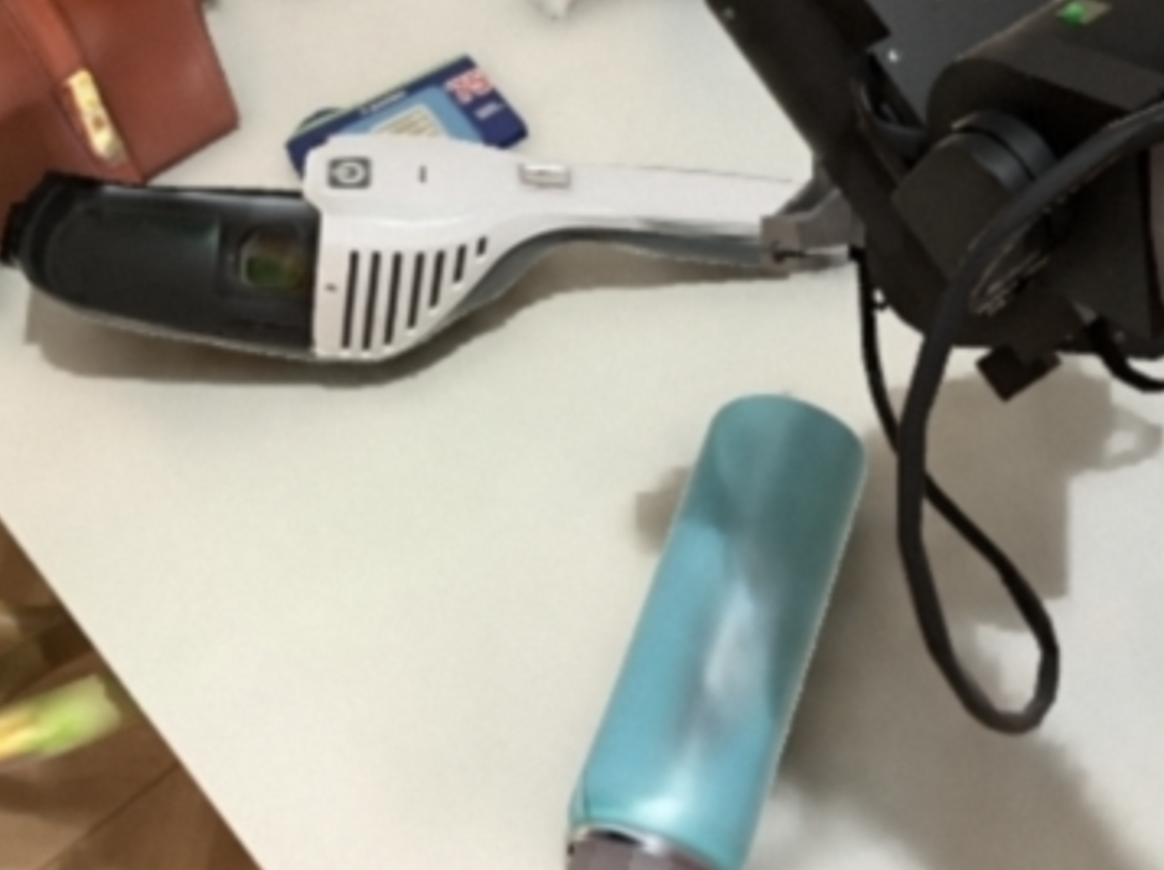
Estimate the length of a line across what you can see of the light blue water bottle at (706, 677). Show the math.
Real size ≈ 7.1 cm
Edges: (626, 651), (794, 707)
Size in pixels = √((794 - 626)² + (707 - 651)²) = 177 px
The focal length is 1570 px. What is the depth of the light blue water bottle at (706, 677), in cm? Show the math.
Distance from the camera = focal length · real size / size in pixels = 1570 · 7.1 / 177 = 63.0 cm
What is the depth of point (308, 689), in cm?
71.2
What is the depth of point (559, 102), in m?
0.912
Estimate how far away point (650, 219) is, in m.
0.767
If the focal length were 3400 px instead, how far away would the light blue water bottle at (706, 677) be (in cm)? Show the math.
Distance from the camera = focal length · real size / size in pixels = 3400 · 7.1 / 177 = 136.4 cm
